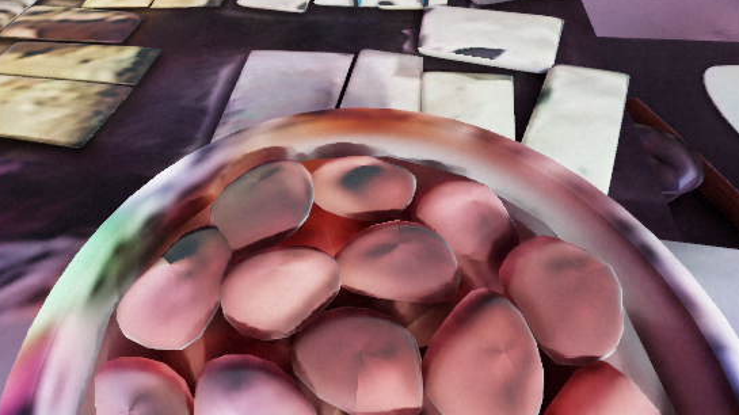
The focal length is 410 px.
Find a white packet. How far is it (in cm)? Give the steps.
Position in the image: (469, 27)
Opposite edges: (420, 27), (557, 46)
Span in the image = √((557 - 420)² + (46 - 27)²) = 138 px
Real span ≈ 14.4 cm
Depth = focal length · real span / span in the image = 410 · 14.4 / 138 = 42.8 cm
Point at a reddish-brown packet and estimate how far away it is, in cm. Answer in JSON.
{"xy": [92, 26], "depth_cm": 52.7}
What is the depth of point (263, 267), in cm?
16.6
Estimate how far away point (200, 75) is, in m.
0.47
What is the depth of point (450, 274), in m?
0.17
